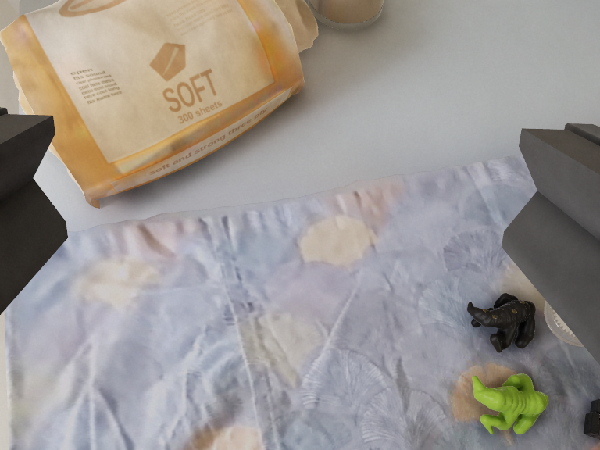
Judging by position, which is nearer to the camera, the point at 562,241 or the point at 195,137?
the point at 562,241

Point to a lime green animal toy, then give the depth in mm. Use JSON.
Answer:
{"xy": [529, 406], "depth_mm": 380}

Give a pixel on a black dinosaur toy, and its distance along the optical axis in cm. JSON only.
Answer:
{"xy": [512, 316], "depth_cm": 40.4}

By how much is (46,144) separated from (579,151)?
3.14 inches

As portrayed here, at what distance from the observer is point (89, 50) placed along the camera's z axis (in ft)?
1.42

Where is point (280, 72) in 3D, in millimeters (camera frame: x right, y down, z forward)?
(-16, -124, 483)

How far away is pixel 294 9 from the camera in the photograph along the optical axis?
0.53 meters

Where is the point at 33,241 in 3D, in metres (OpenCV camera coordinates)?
(-0.040, 0.003, 0.090)

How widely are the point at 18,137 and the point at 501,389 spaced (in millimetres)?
369

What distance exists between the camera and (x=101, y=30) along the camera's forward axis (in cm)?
43.5

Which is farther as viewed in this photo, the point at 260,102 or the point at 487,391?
the point at 260,102

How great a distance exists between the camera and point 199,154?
46.7cm

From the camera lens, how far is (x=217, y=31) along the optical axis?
459 mm

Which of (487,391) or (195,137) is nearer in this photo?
(487,391)

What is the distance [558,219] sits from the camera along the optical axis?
0.09 meters

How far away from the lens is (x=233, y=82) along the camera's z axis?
1.533 feet

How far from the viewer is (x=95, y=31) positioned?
0.43 meters
